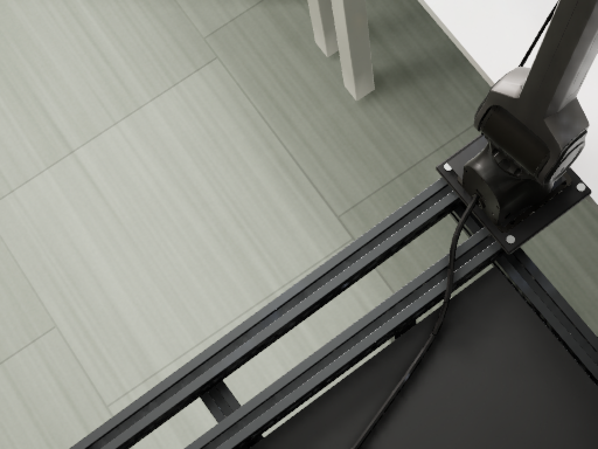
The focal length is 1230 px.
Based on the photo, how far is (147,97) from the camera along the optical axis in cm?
224.4

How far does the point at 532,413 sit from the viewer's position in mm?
1256

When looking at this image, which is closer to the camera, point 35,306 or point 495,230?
point 495,230

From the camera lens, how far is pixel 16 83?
228.1cm

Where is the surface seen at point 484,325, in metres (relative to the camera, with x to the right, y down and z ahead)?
(0.194, 0.106, 1.292)

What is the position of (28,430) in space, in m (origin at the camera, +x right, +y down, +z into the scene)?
(-0.451, 0.344, 2.059)

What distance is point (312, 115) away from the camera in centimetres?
219.8

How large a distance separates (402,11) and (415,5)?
0.085 ft

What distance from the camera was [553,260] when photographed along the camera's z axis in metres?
2.064

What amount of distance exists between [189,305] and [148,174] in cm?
25.7

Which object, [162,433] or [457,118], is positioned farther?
[457,118]

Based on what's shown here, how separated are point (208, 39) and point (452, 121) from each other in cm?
47.6

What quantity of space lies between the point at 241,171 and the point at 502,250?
92.9cm

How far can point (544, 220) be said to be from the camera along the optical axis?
128.9 cm

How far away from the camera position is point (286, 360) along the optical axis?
205.4 centimetres

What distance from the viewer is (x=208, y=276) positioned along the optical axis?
6.946ft

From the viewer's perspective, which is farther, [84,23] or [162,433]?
[84,23]
